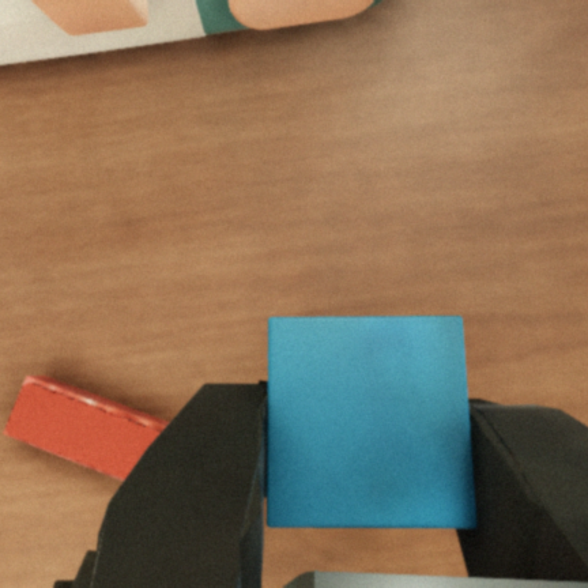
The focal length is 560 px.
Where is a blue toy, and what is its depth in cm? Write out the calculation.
Pixel: (365, 399)
Edges: (371, 315), (371, 527)
Span in the image = 527 - 315 = 212 px
Physical span ≈ 2.9 cm
Depth = focal length * physical span / span in the image = 560 * 2.9 / 212 = 7.7 cm
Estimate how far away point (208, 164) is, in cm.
15.7
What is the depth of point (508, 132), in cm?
15.5
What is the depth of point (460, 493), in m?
0.076
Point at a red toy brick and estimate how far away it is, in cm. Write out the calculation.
Pixel: (112, 423)
Edges: (73, 461), (98, 396)
Span in the image = sqrt((98 - 73)^2 + (461 - 396)^2) = 70 px
Physical span ≈ 1.7 cm
Depth = focal length * physical span / span in the image = 560 * 1.7 / 70 = 13.6 cm
